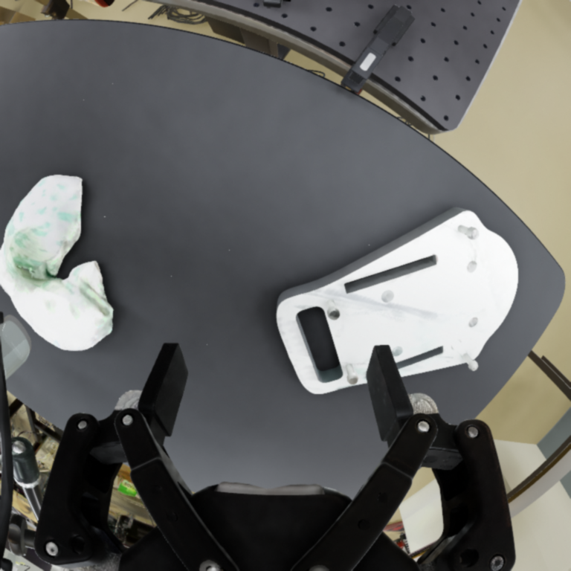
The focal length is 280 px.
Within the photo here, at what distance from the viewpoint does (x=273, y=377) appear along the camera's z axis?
0.33 meters

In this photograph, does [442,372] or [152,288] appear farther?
[442,372]

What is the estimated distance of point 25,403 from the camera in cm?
38.6

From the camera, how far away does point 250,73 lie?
0.20m

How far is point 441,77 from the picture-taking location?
19.2cm

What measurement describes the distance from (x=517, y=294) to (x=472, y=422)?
0.32 m

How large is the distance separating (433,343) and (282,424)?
22.5cm

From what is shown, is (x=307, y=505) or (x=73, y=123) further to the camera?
(x=73, y=123)

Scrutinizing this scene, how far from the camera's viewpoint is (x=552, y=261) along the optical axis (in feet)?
0.87

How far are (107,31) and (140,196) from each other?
0.20m

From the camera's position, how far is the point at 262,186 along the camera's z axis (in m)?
0.24

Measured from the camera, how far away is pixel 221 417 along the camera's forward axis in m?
0.35

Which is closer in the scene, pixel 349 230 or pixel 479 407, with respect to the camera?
pixel 349 230

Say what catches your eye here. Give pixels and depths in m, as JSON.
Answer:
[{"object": "white board", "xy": [456, 324], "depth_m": 0.273}]

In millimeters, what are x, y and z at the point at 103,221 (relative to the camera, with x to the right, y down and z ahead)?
(-194, -68, 254)

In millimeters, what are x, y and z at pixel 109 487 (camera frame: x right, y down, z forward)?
(-67, 77, 73)

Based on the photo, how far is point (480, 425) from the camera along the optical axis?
7.4 cm

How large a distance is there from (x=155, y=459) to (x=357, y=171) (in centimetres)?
25.4
